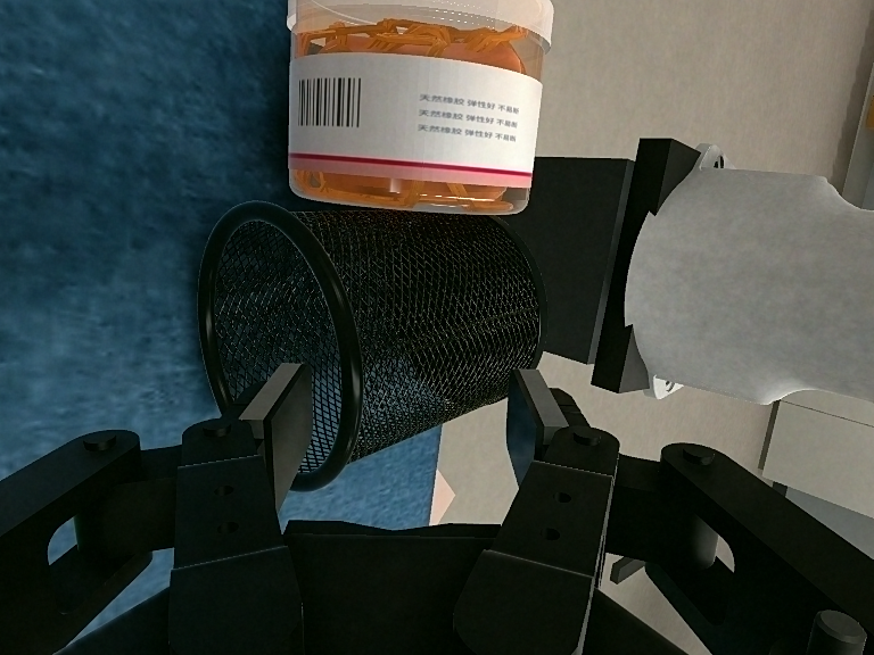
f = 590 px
If the hand keeps moving straight where it points, how far until the fingertips are level with the black mesh pencil cup at (464, 318), in centimeters?
9.3 cm
Robot, is the spot at pixel (13, 321) under 8 cm from your finger tips? (yes/no)
no
how far sideways is the black mesh pencil cup at (464, 318) from the tool tip
(in centimeters)
right 1.9 cm
What's the hand-relative offset to the spot at pixel (176, 217), in centimeters?
left 8.0 cm, up 4.2 cm and forward 6.2 cm
For alignment with the spot at pixel (821, 334), would you move the gripper left or right?
right
What's the remaining forward stroke to the spot at pixel (821, 334), in centimeters?
16.9 cm
